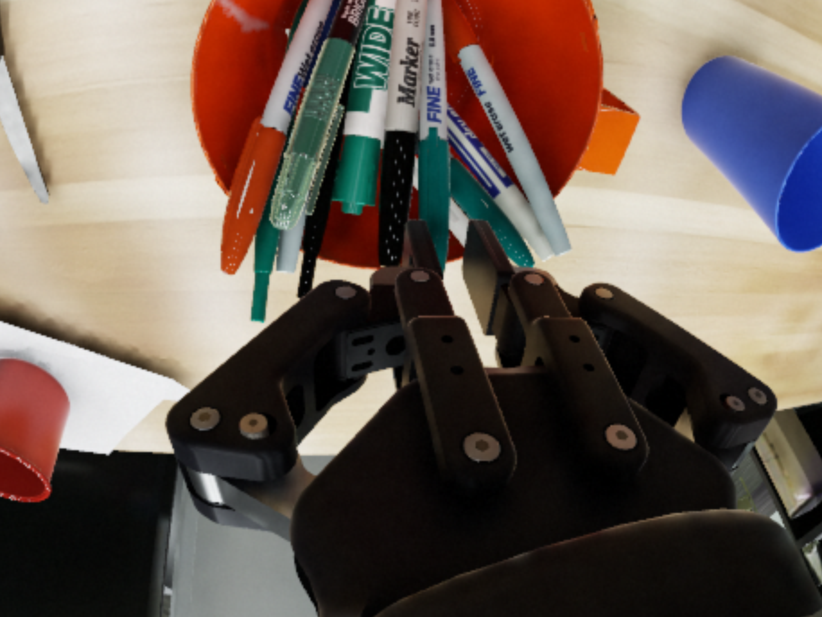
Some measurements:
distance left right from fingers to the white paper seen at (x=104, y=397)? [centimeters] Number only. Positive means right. -22.6
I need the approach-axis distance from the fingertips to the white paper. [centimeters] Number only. 10.9
